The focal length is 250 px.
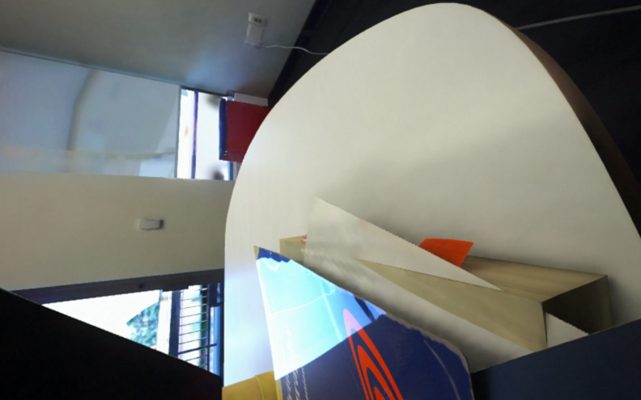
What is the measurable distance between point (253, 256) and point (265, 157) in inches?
8.97

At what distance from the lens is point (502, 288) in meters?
0.083

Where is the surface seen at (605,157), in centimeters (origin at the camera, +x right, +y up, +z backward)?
(10.7, 1.6, -9.1)

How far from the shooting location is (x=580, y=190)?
0.094 m

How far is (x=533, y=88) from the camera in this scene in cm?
10.6

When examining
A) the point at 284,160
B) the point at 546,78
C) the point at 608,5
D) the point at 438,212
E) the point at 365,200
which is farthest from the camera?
the point at 608,5

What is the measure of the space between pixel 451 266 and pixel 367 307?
3.7 cm

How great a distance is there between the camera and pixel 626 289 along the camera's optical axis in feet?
0.279

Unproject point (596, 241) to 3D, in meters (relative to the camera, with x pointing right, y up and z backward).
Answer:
(0.102, -0.015, -0.091)

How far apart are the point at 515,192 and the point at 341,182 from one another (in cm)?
15.2

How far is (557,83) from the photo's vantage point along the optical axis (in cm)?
10.0

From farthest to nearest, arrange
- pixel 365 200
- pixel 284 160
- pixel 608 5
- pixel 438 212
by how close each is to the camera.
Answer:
pixel 608 5
pixel 284 160
pixel 365 200
pixel 438 212

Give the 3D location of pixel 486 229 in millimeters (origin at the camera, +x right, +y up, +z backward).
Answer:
(84, -14, -126)

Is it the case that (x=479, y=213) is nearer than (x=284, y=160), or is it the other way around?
(x=479, y=213)

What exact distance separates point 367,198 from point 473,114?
0.333 feet

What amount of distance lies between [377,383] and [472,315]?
1.59 inches

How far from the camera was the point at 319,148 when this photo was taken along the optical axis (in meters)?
0.294

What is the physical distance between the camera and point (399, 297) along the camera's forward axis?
0.120 meters

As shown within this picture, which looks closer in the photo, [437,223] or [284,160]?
[437,223]

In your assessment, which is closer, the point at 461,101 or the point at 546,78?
the point at 546,78

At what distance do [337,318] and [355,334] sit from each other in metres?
0.015

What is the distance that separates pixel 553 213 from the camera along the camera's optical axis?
0.102 m

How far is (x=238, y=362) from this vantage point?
724mm
